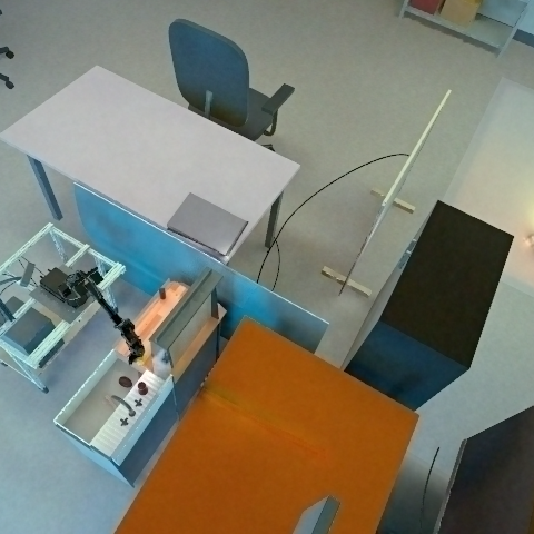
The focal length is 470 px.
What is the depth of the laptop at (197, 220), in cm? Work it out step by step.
Actual size ~ 31.1 cm
Endpoints: (176, 210), (237, 240)
Size in pixels = sqrt((237 - 176)**2 + (240 - 210)**2) = 68 px
Depth = focal length * actual size / size in pixels = 470 * 31.1 / 68 = 215.0 cm
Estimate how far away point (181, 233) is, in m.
2.073
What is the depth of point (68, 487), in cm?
212.4
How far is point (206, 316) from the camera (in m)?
1.991
